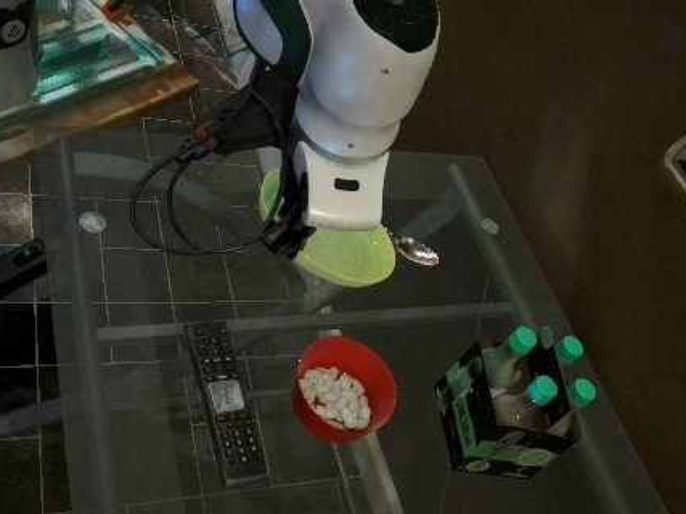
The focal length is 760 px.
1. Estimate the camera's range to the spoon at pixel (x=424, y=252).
approx. 107.1cm
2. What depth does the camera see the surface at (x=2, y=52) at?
approx. 88.0cm
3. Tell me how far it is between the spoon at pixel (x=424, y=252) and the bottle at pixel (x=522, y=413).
approx. 32.7cm
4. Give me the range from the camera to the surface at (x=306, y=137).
approx. 61.8cm
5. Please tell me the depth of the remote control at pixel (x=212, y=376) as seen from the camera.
approx. 80.0cm
